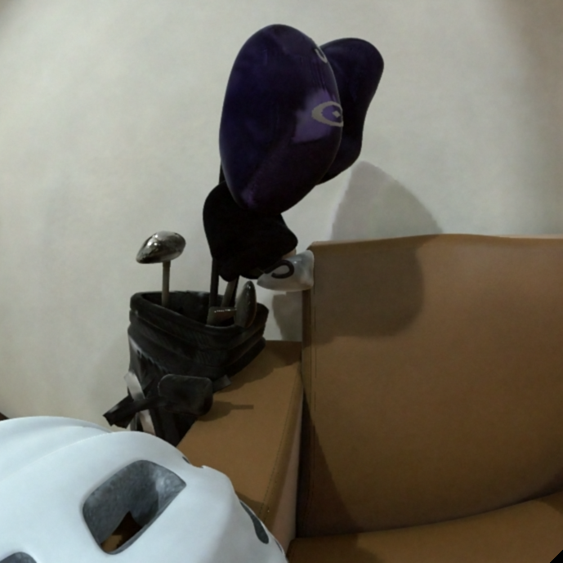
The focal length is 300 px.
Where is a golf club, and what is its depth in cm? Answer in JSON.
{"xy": [245, 230], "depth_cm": 26.6}
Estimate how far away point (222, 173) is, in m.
0.30
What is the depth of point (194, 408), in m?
0.26
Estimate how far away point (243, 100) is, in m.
0.22
